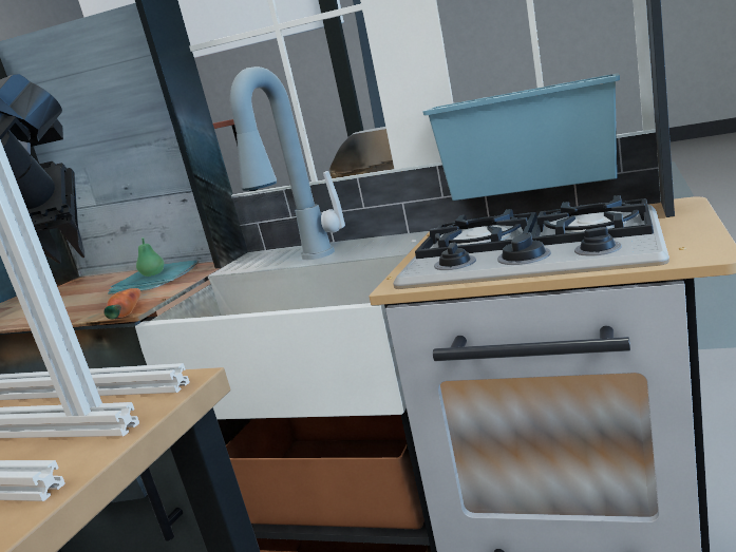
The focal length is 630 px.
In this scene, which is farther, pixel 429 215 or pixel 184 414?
pixel 429 215

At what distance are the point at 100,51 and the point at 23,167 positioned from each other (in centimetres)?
28.7

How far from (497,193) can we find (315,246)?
0.275 metres

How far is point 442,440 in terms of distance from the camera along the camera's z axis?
74.7cm

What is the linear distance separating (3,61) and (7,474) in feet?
2.839

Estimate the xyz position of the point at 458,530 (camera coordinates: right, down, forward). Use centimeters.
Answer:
(11.5, 31.9, 78.3)

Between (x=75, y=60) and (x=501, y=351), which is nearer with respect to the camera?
(x=501, y=351)

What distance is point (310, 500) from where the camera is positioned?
2.903 ft

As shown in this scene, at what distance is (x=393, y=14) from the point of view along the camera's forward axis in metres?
0.875

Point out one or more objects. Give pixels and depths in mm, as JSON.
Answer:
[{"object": "turquoise folded cloth", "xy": [133, 282], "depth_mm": 1009}, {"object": "oven door", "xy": [548, 512], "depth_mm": 741}, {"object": "tap spout", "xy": [253, 164], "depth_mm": 839}]

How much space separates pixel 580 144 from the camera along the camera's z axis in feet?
2.643

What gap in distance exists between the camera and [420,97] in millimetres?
899

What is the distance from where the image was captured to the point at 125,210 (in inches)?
43.55

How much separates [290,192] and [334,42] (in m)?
1.076

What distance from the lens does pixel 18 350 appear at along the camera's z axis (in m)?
0.962

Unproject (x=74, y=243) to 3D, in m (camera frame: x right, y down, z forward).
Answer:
(-0.402, -0.045, 0.916)

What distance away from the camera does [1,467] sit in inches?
18.68

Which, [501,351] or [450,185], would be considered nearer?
[501,351]
